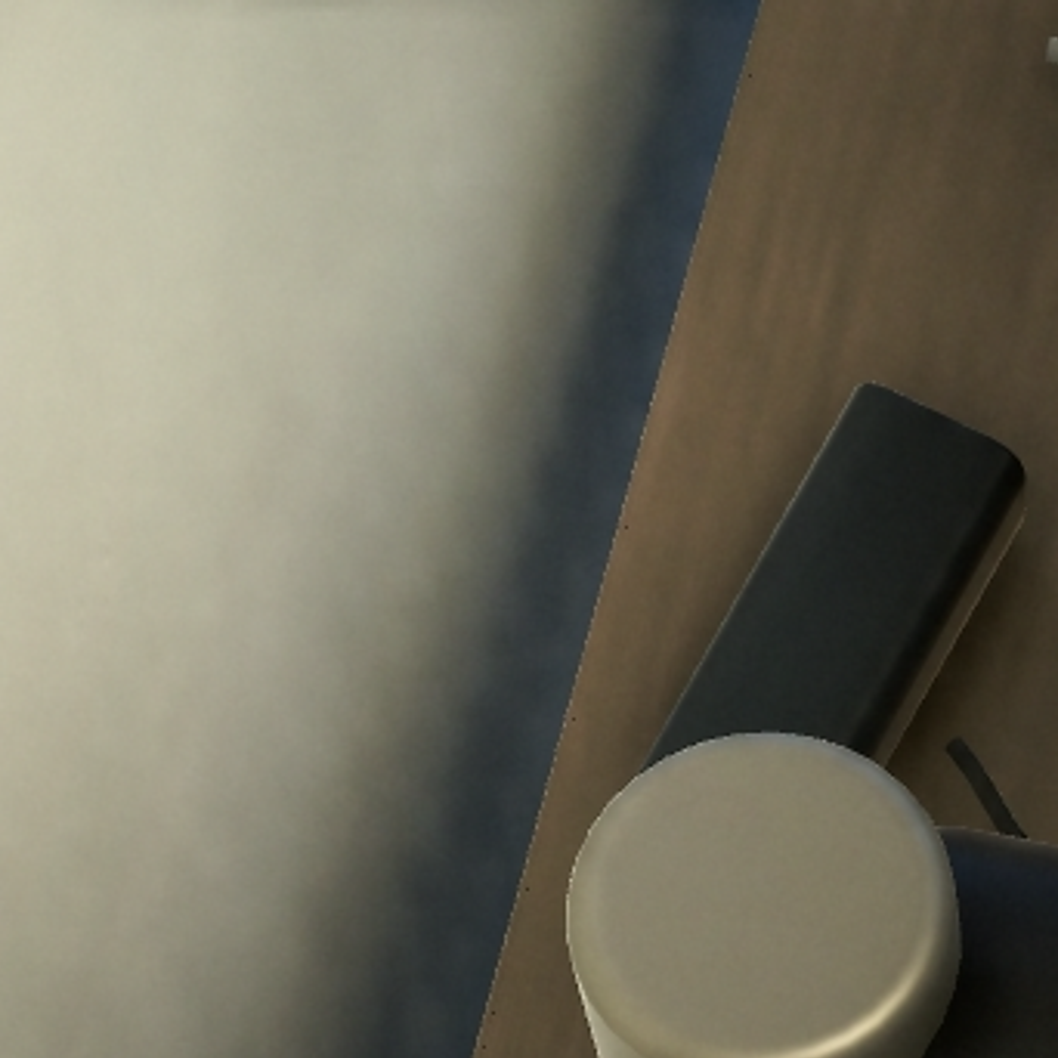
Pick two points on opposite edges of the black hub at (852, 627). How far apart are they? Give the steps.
Actual size ≈ 4.2 cm
Opposite edges: (751, 570), (937, 675)
Size in the image = √((937 − 751)² + (675 − 570)²) = 214 px
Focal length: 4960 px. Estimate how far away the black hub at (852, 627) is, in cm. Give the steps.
Depth = focal length × actual size / size in the image = 4960 × 4.2 / 214 = 97.3 cm
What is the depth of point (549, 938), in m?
0.97
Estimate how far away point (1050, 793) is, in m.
0.98
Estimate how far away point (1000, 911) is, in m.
0.62
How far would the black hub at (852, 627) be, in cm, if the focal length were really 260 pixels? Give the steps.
Depth = focal length × actual size / size in the image = 260 × 4.2 / 214 = 5.1 cm
